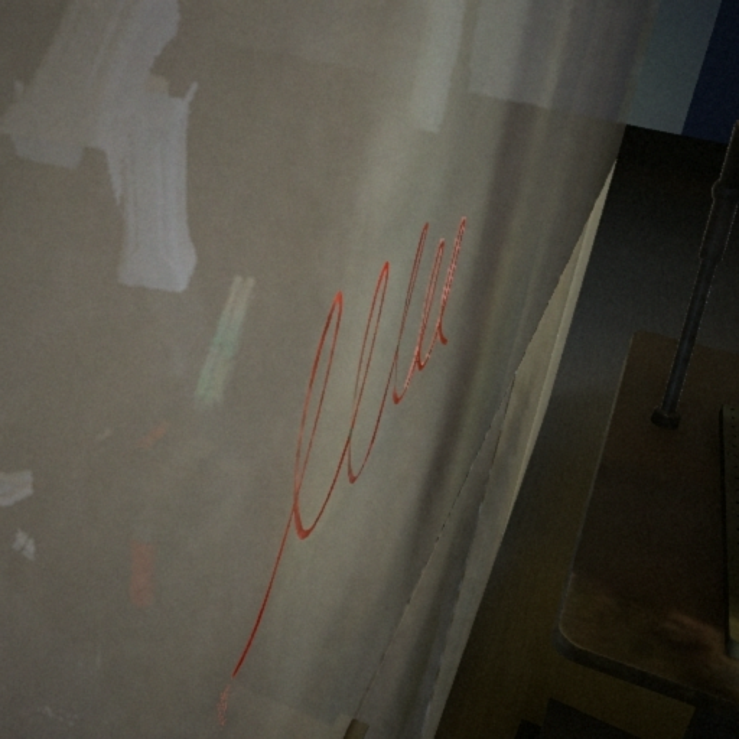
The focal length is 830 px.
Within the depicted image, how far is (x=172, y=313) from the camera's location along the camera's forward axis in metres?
0.137

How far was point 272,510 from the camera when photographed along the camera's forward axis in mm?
219

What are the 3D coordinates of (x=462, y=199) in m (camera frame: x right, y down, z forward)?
(0.040, -0.072, 0.352)

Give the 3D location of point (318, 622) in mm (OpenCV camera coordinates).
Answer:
(-19, 96, 312)

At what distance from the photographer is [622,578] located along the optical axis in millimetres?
691

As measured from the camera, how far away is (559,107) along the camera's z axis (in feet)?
2.002

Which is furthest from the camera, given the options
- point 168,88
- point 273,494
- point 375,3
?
point 273,494

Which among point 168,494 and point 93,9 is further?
point 168,494

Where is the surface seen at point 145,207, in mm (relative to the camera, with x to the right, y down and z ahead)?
(-33, -24, 121)

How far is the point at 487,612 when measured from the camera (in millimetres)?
1937

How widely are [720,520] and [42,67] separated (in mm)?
815

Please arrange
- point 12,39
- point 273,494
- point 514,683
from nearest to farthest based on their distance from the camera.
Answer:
1. point 12,39
2. point 273,494
3. point 514,683

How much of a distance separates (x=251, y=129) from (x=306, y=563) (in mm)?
163

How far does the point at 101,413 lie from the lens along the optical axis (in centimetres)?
12.5

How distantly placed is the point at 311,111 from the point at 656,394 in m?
0.951

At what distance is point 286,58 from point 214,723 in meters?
0.170

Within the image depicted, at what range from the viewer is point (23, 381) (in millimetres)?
105

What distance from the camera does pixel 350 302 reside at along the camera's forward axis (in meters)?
0.234

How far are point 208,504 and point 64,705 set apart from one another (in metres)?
0.049

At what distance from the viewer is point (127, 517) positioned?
142 millimetres

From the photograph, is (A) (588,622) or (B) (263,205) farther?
(A) (588,622)

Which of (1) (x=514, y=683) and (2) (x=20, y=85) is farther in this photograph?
(1) (x=514, y=683)

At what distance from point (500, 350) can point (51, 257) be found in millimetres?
610
